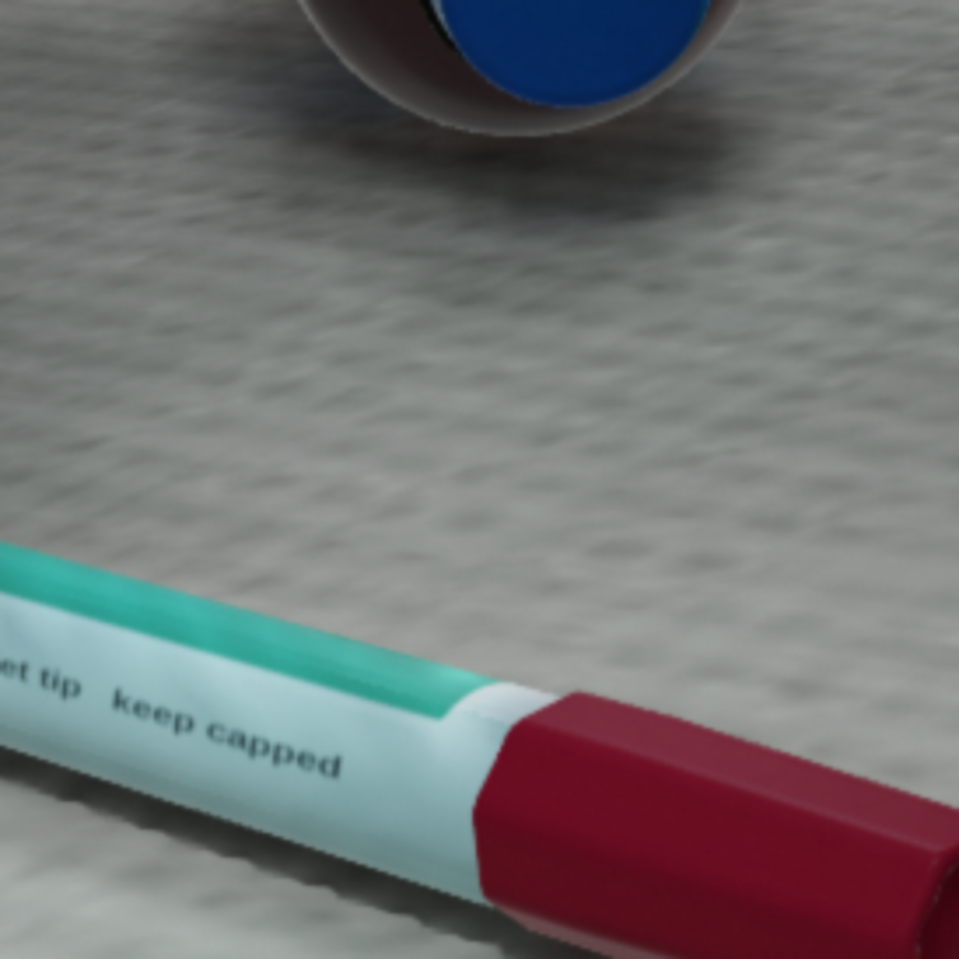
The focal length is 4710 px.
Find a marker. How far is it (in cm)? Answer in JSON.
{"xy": [229, 694], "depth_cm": 33.6}
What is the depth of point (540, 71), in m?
0.483
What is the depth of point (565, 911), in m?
0.312
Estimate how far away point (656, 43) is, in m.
0.482
